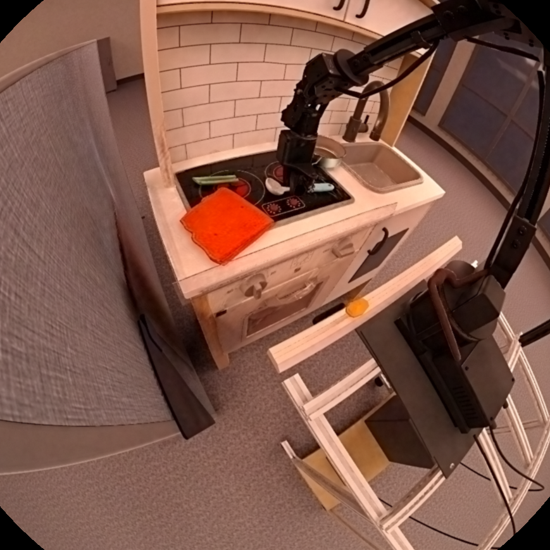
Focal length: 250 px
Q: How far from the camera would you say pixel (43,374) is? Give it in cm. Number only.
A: 7.0
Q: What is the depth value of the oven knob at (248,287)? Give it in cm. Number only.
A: 35.0
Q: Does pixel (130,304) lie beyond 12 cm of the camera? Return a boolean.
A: True
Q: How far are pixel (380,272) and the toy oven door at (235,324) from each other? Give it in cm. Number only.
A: 91.6
